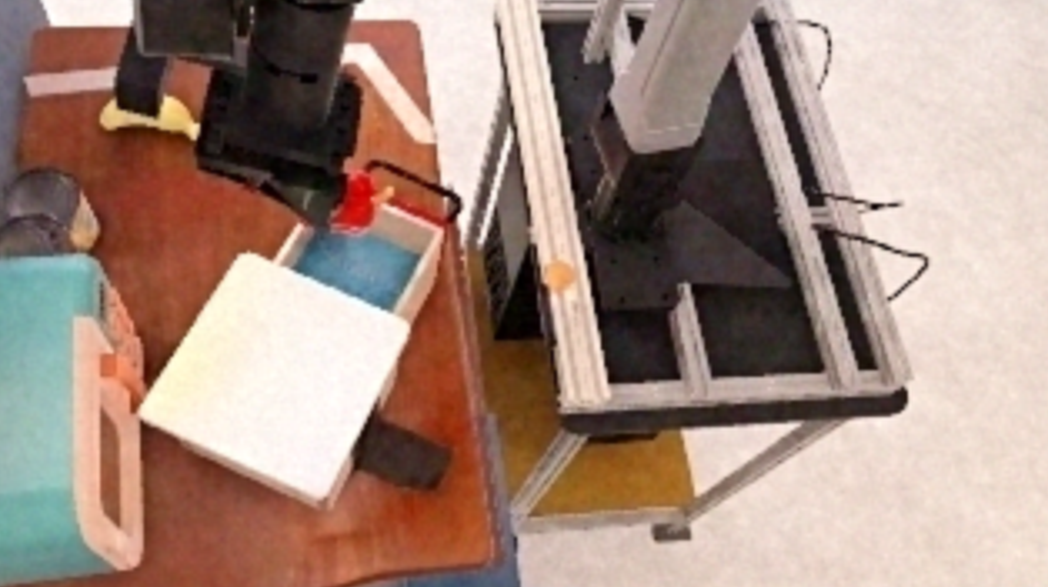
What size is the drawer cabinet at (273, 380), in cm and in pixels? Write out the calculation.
True size: about 16.6 cm
Endpoints: (230, 468), (322, 283)
Size in the image = sqrt((322 - 230)^2 + (468 - 283)^2) = 207 px
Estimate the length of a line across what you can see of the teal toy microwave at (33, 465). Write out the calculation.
True size: about 23.2 cm
Endpoints: (31, 583), (38, 256)
Size in the image = sqrt((38 - 31)^2 + (583 - 256)^2) = 327 px
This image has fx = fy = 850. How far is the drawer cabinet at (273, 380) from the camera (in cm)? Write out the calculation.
Depth = focal length * true size / size in the image = 850 * 16.6 / 207 = 68.2 cm
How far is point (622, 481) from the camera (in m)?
1.251
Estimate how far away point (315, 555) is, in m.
0.685
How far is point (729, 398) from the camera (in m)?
0.775
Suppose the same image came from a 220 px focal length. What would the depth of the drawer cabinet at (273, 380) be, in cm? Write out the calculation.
Depth = focal length * true size / size in the image = 220 * 16.6 / 207 = 17.6 cm
